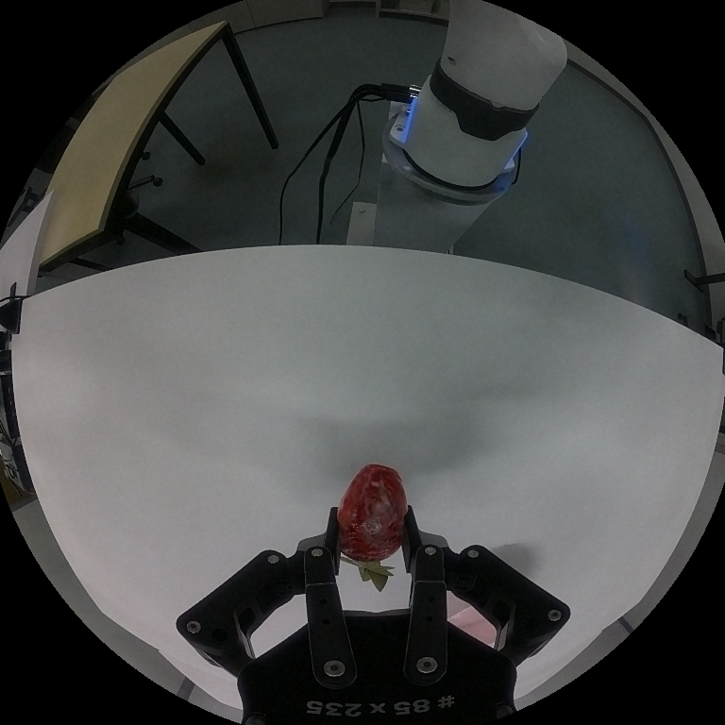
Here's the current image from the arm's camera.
**Which object has the greater depth, the red strawberry seen at (x=385, y=501) or the surface at (x=247, y=171)?**
surface at (x=247, y=171)

**Guess how far the surface at (x=253, y=137) is from the lens. Report lengths in millimeters. Just the number.**
869

**Check if the surface at (x=93, y=292) is closer to camera than the surface at (x=554, y=221). Reply YES or NO.**
YES.

